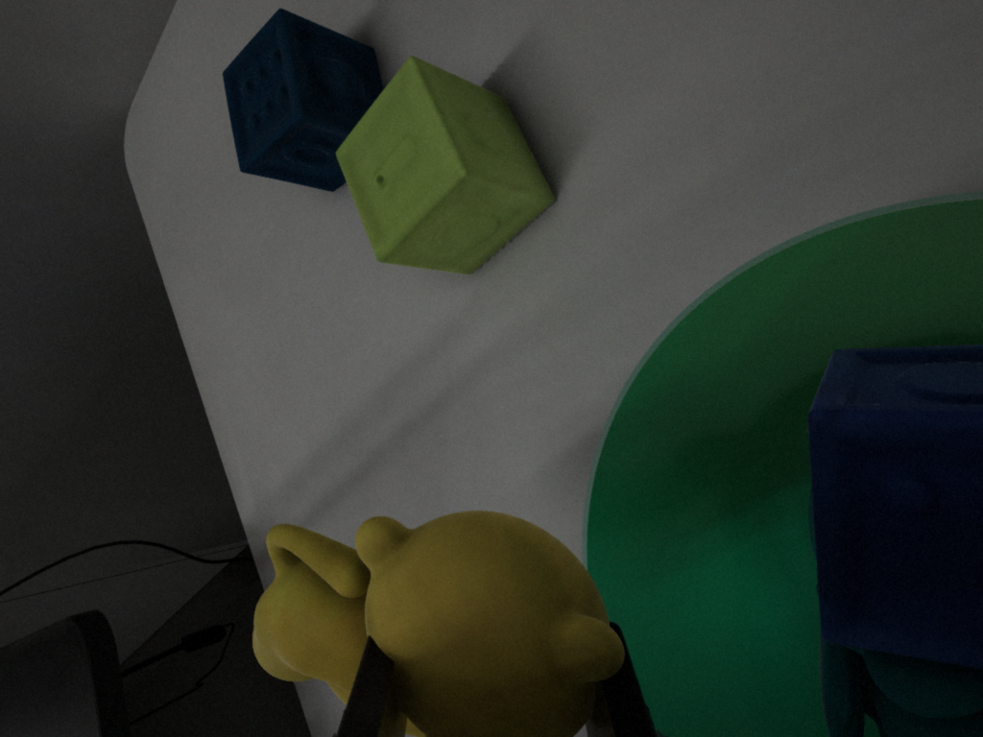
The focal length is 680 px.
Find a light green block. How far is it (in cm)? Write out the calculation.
Position in the image: (414, 157)
Edge pixels: (373, 103), (501, 247)
Span in the image = √((501 - 373)² + (247 - 103)²) = 193 px
Real span ≈ 7.5 cm
Distance = focal length · real span / span in the image = 680 · 7.5 / 193 = 26.4 cm
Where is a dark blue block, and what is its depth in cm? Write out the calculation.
Position in the image: (283, 108)
Edge pixels: (264, 177), (325, 27)
Span in the image = √((325 - 264)² + (177 - 27)²) = 162 px
Real span ≈ 7.5 cm
Distance = focal length · real span / span in the image = 680 · 7.5 / 162 = 31.5 cm
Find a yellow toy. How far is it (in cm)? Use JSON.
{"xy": [488, 632], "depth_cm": 10.8}
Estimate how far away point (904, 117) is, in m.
0.19
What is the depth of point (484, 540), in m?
0.12
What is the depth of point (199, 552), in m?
1.60
